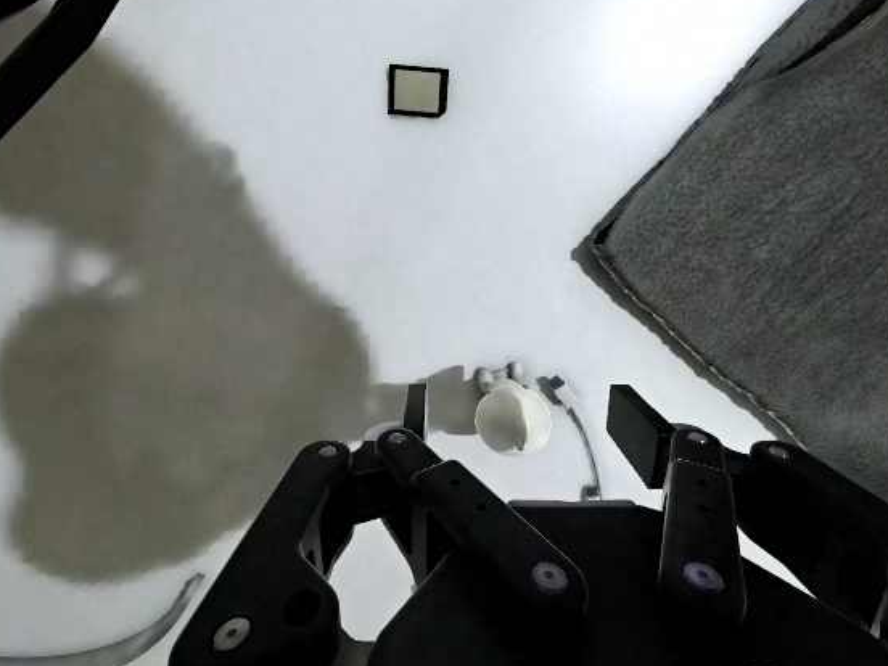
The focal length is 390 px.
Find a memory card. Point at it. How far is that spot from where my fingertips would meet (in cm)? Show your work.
Where the fingertips would meet: at (516, 399), depth ≈ 16.6 cm
Memory card: at (402, 100), depth ≈ 21.2 cm
Ahead = object depth - fingertip depth = 21.2 - 16.6 = 4.6 cm
Right of the fingertips ≈ -5.2 cm
Down from the fingertips ≈ -15.1 cm
Total distance = √(ahead² + right² + down²) = √(4.6² + (-5.2)² + (-15.1)²) = 16.6 cm
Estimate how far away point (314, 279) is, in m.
0.247
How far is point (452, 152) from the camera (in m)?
0.224
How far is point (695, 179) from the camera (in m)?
0.220
